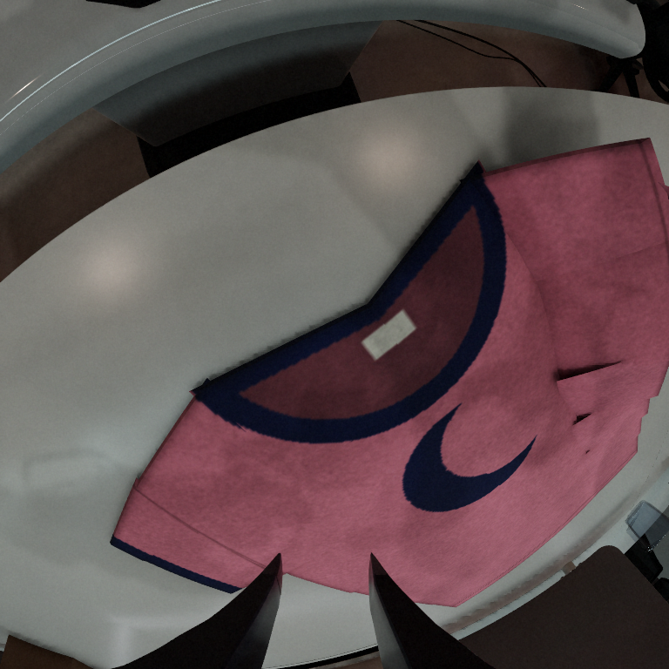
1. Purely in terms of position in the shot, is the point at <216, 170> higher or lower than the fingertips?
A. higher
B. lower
A
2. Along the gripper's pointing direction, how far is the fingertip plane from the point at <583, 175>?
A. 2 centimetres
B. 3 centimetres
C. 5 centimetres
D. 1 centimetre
B
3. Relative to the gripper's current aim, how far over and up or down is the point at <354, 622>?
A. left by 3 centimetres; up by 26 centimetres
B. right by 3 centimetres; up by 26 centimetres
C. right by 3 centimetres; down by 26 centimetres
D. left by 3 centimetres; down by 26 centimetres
C
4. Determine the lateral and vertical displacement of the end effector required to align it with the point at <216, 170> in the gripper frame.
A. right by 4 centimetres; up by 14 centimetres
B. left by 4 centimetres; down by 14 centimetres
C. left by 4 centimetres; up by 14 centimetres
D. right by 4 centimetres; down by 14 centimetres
C
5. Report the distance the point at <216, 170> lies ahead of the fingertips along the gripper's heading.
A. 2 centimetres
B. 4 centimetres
B
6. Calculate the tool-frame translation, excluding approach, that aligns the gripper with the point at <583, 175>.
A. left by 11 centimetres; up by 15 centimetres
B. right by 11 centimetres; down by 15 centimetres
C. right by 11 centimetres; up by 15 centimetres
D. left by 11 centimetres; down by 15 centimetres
C
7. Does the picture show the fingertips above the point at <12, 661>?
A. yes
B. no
A
